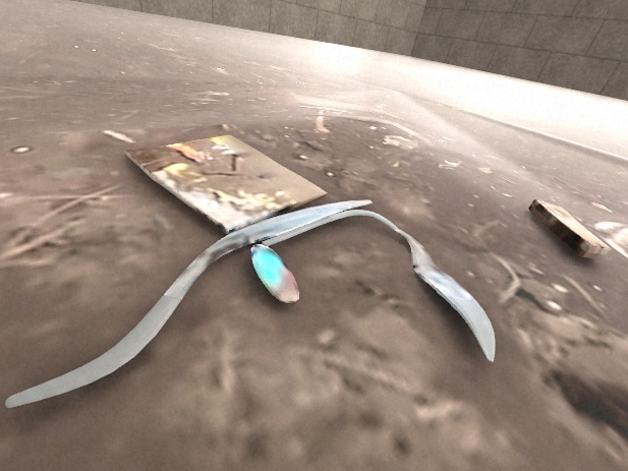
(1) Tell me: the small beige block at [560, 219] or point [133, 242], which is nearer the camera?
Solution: Point [133, 242]
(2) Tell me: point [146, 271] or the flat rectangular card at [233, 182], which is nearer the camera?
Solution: Point [146, 271]
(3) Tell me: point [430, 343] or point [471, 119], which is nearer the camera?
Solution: Point [430, 343]
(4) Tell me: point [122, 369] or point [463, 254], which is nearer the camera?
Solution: Point [122, 369]
